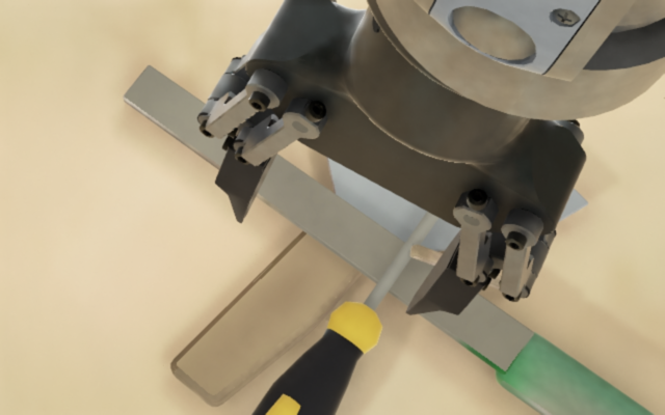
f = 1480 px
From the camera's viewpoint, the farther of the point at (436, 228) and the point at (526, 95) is the point at (436, 228).
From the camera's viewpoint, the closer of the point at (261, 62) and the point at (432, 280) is the point at (261, 62).
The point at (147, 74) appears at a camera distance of 24.7 inches.
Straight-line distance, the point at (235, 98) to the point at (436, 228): 8.6 inches.
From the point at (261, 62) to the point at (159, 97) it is 9.5 inches.
